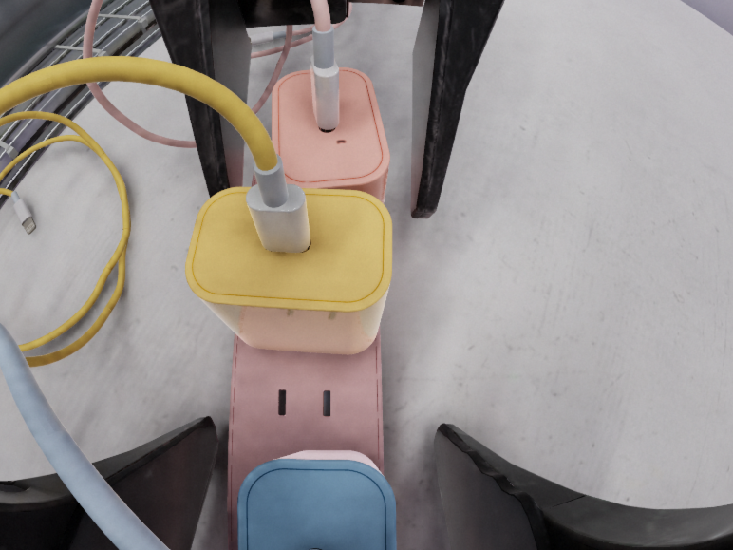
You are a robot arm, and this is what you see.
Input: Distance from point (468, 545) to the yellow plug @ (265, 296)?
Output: 7.8 centimetres.
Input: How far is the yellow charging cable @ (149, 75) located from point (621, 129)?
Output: 25.0 centimetres.
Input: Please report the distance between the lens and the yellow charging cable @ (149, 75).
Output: 3.9 centimetres.
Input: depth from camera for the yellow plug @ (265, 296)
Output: 7.5 centimetres.
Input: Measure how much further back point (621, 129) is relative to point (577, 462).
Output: 7.1 centimetres.
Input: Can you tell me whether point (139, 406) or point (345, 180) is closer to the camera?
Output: Point (345, 180).
